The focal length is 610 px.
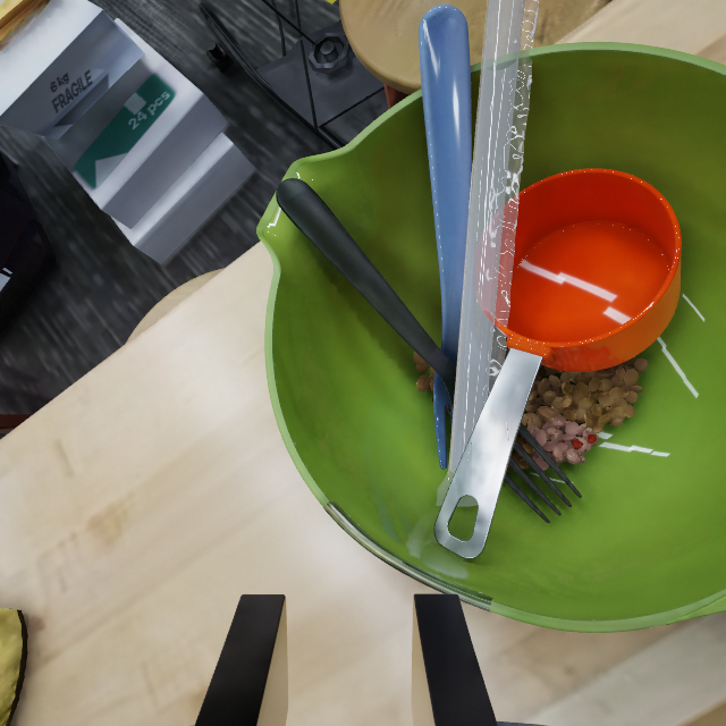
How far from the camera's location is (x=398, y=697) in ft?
0.86

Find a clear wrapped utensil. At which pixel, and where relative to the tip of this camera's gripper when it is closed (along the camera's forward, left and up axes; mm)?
[495, 195], offset (111, -48, 106)

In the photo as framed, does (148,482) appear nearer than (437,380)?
No

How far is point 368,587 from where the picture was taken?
0.28 m

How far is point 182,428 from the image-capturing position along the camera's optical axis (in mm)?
325

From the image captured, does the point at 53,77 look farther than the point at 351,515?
Yes

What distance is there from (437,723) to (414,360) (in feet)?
0.68

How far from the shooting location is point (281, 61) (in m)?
1.42

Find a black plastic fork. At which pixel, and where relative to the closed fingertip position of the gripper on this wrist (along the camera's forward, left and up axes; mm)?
(357, 275), offset (136, 0, 82)

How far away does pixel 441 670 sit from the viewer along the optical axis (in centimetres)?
8.0

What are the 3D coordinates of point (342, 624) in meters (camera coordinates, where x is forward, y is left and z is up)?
(0.275, 0.009, -0.118)

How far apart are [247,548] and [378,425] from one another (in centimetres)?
9.8

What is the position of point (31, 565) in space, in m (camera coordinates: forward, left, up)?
(0.335, 0.182, -0.111)

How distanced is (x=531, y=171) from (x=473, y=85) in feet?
0.17

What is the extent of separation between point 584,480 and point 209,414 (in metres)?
0.19

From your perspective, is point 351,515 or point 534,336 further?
point 534,336

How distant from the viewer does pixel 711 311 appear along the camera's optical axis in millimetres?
239

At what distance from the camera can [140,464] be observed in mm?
328

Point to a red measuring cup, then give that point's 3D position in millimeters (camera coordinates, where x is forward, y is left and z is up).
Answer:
[574,264], at (254, -88, 41)

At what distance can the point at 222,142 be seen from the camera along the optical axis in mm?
1435
